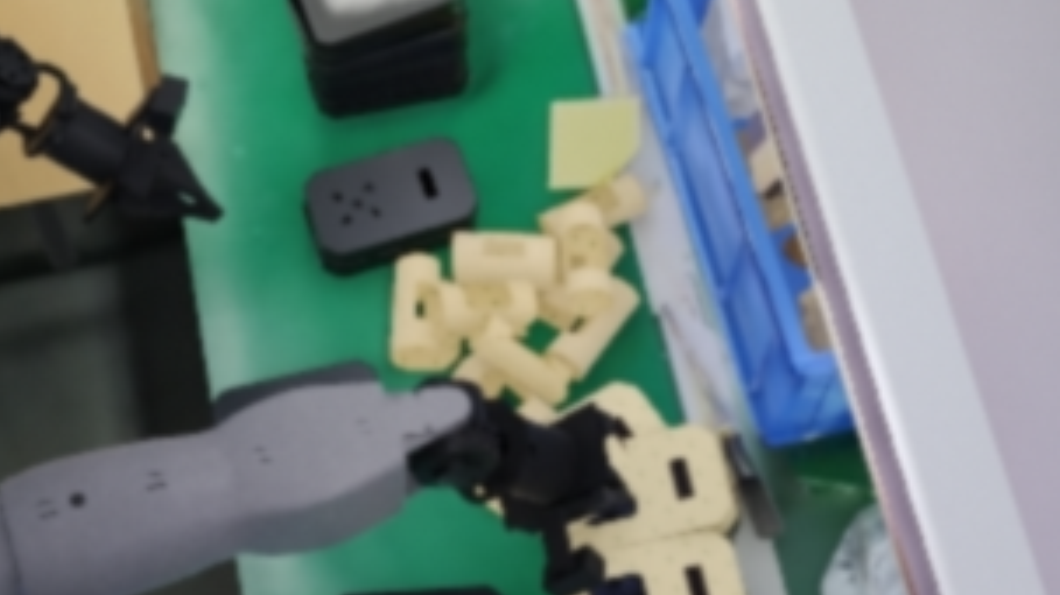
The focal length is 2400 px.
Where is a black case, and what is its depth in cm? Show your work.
Location: (421, 176)
Endpoints: (311, 223), (471, 175)
Apparent size = √((471 − 311)² + (223 − 175)²) = 167 px
True size ≈ 15.0 cm
Distance = focal length × true size / apparent size = 2400 × 15.0 / 167 = 215.6 cm
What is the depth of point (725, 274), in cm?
212.7
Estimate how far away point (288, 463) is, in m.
1.669
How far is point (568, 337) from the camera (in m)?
2.077
